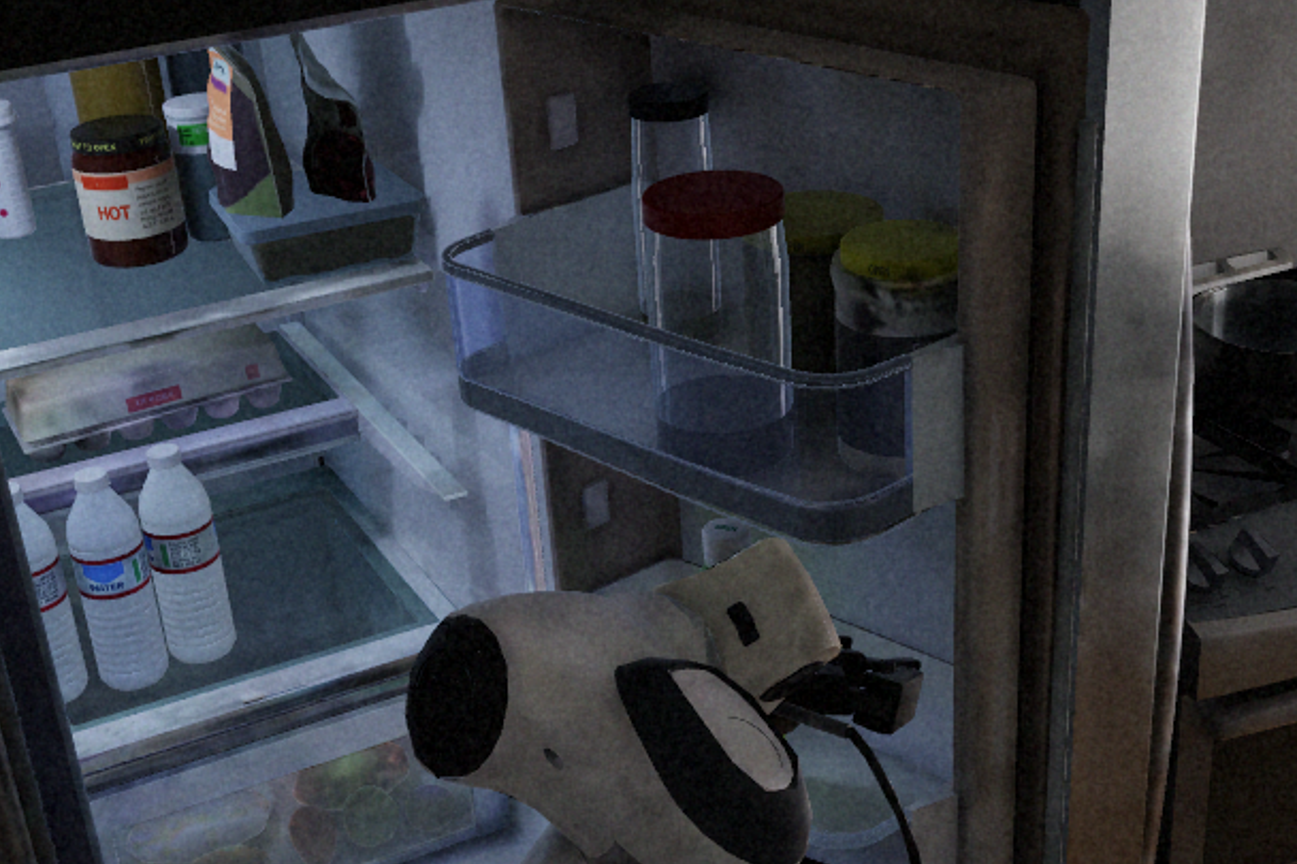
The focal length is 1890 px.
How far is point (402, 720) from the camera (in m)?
1.69
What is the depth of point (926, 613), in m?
1.25
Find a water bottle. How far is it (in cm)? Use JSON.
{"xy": [116, 630], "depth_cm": 163.1}
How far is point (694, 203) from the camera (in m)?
1.01
